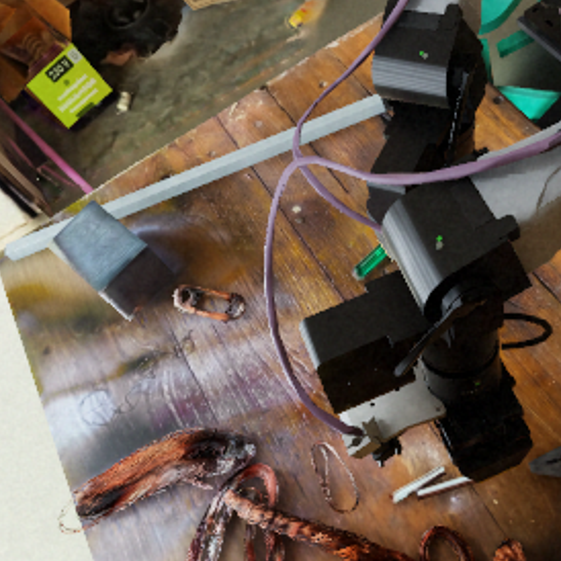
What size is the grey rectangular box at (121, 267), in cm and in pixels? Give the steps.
Real span ≈ 14.7 cm
Edge pixels: (70, 221), (153, 296)
Span in the image = √((153 − 70)² + (296 − 221)²) = 112 px
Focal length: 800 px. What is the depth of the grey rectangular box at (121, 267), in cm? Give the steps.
Distance = focal length × real span ÷ span in the image = 800 × 14.7 ÷ 112 = 105.0 cm
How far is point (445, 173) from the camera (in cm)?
46.6
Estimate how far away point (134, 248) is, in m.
0.977
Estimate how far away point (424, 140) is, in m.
0.651
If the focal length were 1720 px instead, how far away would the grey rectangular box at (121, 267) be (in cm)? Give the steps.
Distance = focal length × real span ÷ span in the image = 1720 × 14.7 ÷ 112 = 225.8 cm
